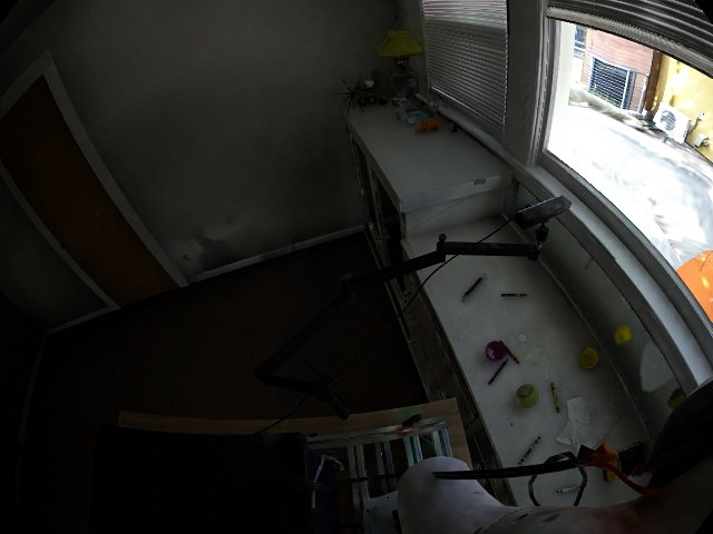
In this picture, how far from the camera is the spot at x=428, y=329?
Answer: 101.3 cm.
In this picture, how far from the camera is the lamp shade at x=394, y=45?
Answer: 111.8 cm.
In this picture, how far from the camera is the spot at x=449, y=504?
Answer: 22.4 cm.
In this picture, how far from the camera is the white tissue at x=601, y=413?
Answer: 54.6 cm.
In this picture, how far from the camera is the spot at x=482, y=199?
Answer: 103.6 cm.
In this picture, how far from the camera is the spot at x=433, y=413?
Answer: 71.2 cm.
